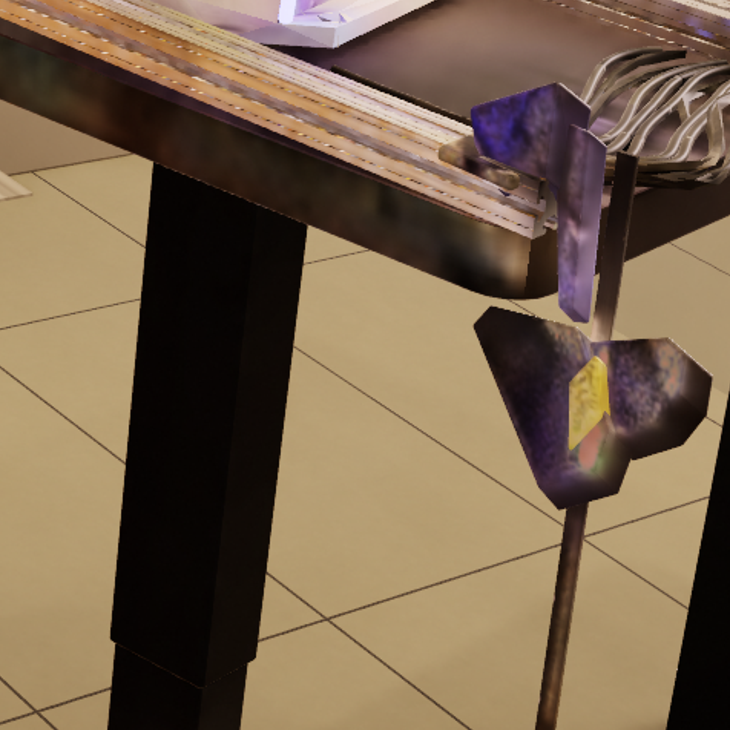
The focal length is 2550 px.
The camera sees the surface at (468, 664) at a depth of 2.2 metres.
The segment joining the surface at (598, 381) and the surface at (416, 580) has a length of 1.3 metres.
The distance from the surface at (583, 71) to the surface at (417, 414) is 1.4 metres.
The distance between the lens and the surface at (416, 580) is 2.3 metres.
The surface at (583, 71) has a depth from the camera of 1.2 metres.
